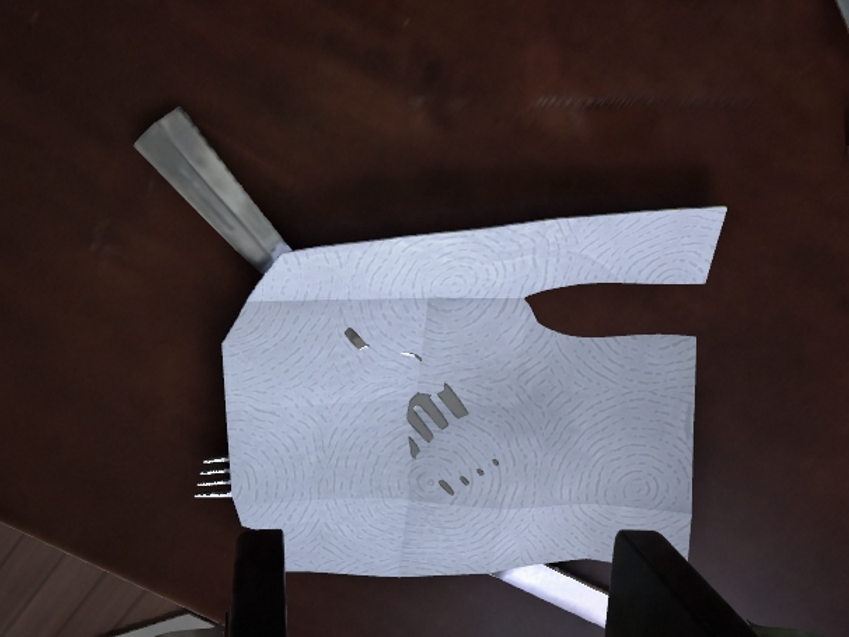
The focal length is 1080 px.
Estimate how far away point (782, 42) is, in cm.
32.5
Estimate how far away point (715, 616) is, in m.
0.135
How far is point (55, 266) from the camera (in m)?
0.343
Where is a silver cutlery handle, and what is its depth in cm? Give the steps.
Pixel: (166, 149)
Endpoints: (197, 211), (233, 176)
Size in the image = sqrt((233 - 197)^2 + (211 - 176)^2) = 50 px
Real size ≈ 1.6 cm
Depth = focal length * real size / size in the image = 1080 * 1.6 / 50 = 34.6 cm
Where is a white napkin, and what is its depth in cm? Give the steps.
Pixel: (331, 469)
Endpoints: (225, 413), (694, 383)
Size in the image = sqrt((694 - 225)^2 + (413 - 383)^2) = 470 px
Real size ≈ 16.2 cm
Depth = focal length * real size / size in the image = 1080 * 16.2 / 470 = 37.2 cm
